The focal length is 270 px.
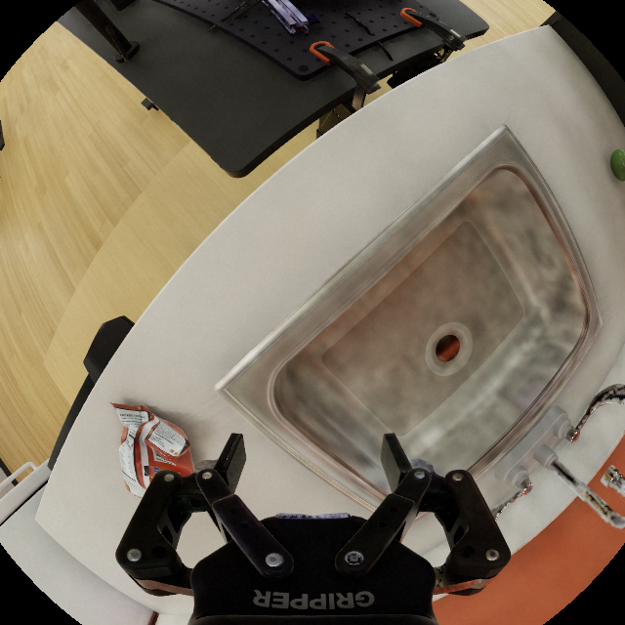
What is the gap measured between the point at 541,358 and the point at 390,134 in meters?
0.41

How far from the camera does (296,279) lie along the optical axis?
250 millimetres

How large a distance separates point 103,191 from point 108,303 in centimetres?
60.7

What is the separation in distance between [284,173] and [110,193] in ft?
4.54

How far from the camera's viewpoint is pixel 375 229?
24.3cm

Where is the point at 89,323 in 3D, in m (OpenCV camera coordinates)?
(-1.238, 0.062, 1.123)

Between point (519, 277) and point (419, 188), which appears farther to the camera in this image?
point (519, 277)

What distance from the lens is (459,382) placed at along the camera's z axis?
391mm

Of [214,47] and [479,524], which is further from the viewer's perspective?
[214,47]

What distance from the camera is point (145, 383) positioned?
0.27 m

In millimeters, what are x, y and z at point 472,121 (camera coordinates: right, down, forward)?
(191, -228, 222)

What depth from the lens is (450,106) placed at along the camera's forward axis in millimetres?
220

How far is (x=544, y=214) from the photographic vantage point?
0.24 m

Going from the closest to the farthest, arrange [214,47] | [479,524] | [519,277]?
[479,524], [214,47], [519,277]

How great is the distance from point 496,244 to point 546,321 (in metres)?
0.17

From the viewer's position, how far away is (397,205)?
0.24m

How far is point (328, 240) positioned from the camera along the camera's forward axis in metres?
0.24
